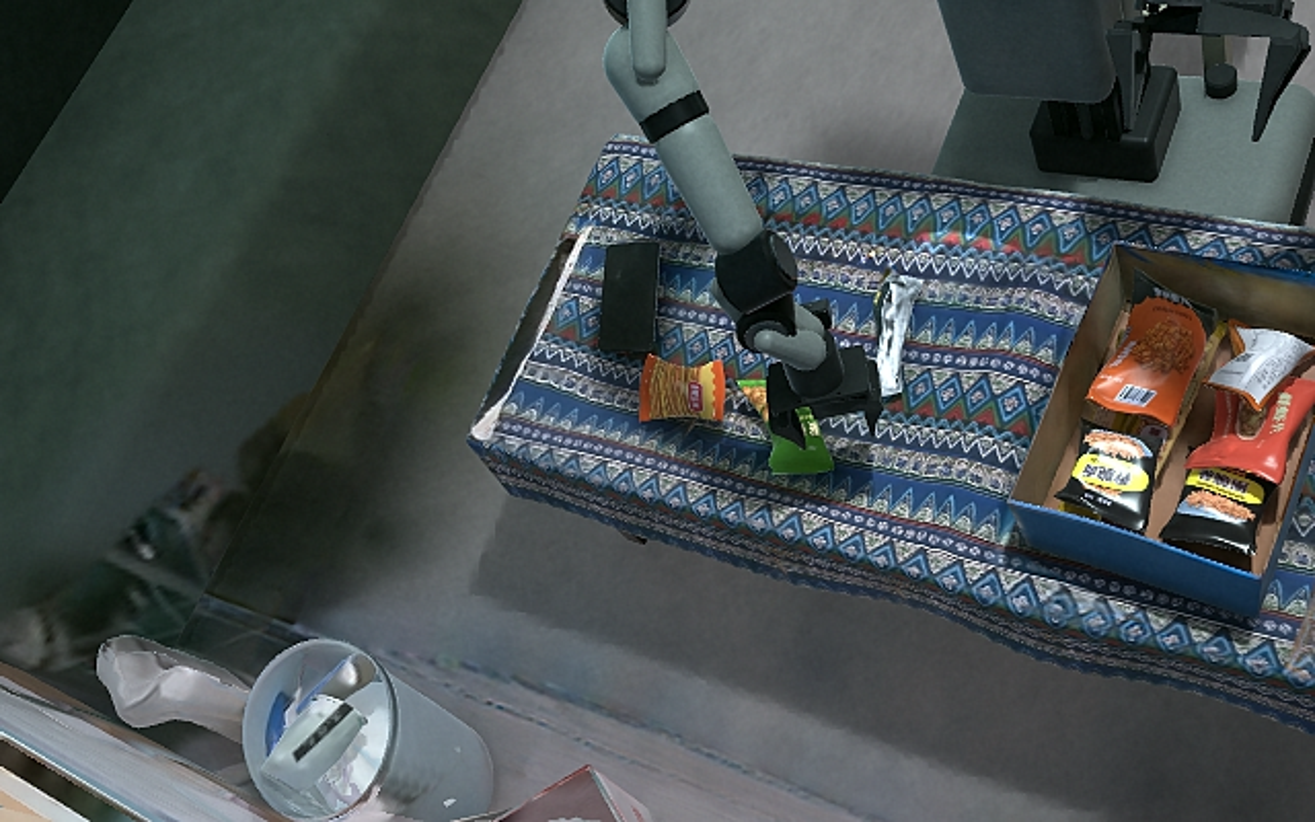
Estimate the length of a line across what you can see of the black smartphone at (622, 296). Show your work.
Real size ≈ 7.4 cm
Opposite edges: (602, 295), (657, 298)
Size in pixels = √((657 − 602)² + (298 − 295)²) = 55 px
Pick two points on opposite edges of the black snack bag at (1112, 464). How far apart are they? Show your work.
Real size ≈ 8.7 cm
Opposite edges: (1099, 515), (1121, 431)
Size in pixels = √((1121 − 1099)² + (515 − 431)²) = 87 px
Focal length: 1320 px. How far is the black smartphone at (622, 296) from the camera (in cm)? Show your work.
Distance = focal length × real size ÷ size in pixels = 1320 × 7.4 ÷ 55 = 177.6 cm
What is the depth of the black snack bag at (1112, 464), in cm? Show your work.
Distance = focal length × real size ÷ size in pixels = 1320 × 8.7 ÷ 87 = 132.0 cm
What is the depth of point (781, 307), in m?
1.254
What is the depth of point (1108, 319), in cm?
141.0
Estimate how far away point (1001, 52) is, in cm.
141.3
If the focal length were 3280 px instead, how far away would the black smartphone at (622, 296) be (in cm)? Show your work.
Distance = focal length × real size ÷ size in pixels = 3280 × 7.4 ÷ 55 = 441.3 cm
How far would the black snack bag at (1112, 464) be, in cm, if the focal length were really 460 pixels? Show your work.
Distance = focal length × real size ÷ size in pixels = 460 × 8.7 ÷ 87 = 46.0 cm
